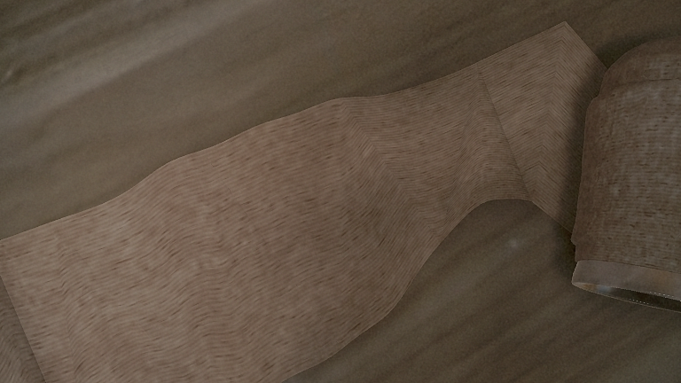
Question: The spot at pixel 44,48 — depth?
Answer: About 0.209 meters

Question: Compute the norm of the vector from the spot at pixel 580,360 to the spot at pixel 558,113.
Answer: About 0.081 meters

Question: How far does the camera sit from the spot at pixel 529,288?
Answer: About 0.213 meters

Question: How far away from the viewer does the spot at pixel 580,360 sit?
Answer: About 0.211 meters

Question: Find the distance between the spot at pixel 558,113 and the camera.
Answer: About 0.219 meters

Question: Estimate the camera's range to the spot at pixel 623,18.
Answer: About 0.228 meters

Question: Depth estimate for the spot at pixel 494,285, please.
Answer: About 0.212 meters

